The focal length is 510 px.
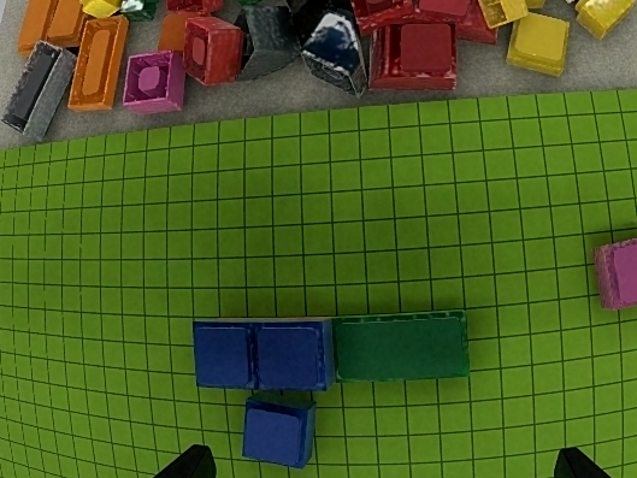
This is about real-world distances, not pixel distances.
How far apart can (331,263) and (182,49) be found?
0.15 meters

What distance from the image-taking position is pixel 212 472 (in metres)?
0.12

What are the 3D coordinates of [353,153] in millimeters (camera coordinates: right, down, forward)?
(18, -45, 262)

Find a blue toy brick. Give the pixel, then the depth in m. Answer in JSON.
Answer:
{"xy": [270, 429], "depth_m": 0.236}

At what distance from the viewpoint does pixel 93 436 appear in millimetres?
284

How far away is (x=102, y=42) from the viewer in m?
0.30

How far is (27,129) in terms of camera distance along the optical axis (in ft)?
0.98

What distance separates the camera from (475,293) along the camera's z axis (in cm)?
24.3

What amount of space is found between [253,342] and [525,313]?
0.13 m

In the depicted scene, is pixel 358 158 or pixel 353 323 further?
pixel 358 158

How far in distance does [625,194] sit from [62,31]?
377mm

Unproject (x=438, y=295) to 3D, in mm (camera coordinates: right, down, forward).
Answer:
(59, 29, 247)

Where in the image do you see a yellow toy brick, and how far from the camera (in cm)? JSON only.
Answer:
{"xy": [534, 43], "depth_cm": 23.9}

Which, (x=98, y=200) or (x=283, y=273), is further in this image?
(x=98, y=200)

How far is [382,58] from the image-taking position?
0.832ft

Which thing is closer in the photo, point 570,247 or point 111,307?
point 570,247

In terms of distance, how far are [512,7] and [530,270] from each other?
13.8cm

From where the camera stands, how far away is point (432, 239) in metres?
0.25

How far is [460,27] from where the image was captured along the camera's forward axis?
0.813ft
